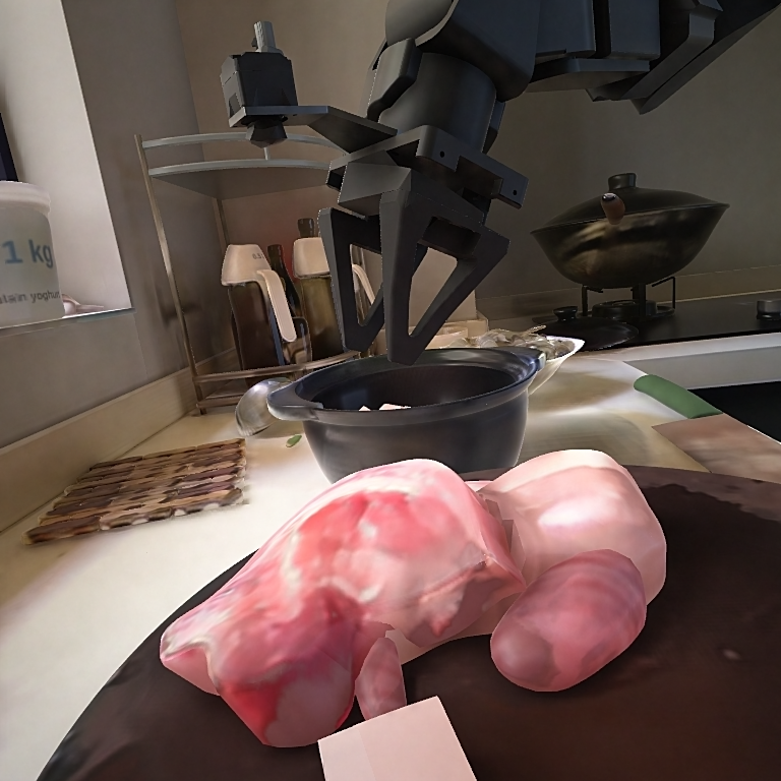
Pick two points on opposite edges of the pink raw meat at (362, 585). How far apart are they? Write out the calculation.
Actual size ≈ 9.7 cm
Opposite edges: (216, 694), (481, 498)
Size in the image = √((481 - 216)² + (694 - 498)²) = 330 px
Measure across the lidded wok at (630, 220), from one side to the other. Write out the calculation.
Actual size ≈ 19.0 cm
Opposite edges: (609, 189), (668, 276)
Size in the image = √((668 - 609)² + (276 - 189)²) = 105 px
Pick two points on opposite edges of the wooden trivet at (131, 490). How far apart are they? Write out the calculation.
Actual size ≈ 15.1 cm
Opposite edges: (52, 506), (244, 469)
Size in the image = √((244 - 52)² + (506 - 469)²) = 196 px
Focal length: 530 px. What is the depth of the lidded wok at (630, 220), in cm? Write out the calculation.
Distance from the camera = focal length × actual size / size in the image = 530 × 19.0 / 105 = 95.9 cm
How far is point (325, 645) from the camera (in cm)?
15.4
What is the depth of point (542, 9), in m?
0.27
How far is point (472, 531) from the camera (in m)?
0.17
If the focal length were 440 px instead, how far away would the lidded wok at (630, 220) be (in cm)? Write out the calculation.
Distance from the camera = focal length × actual size / size in the image = 440 × 19.0 / 105 = 79.6 cm
